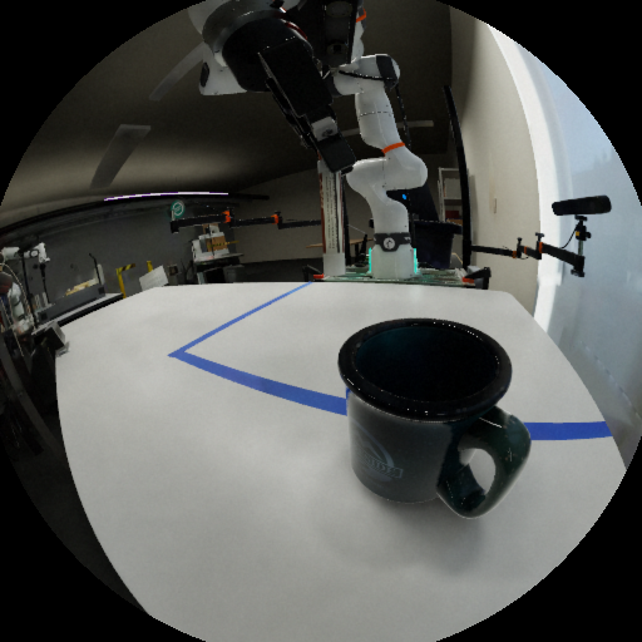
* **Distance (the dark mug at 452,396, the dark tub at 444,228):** 81cm.
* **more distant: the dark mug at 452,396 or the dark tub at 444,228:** The dark tub.
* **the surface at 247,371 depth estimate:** 30cm.
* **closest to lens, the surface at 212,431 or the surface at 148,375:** The surface at 212,431.
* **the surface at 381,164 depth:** 56cm.
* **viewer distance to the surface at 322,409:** 22cm.
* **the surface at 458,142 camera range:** 60cm.
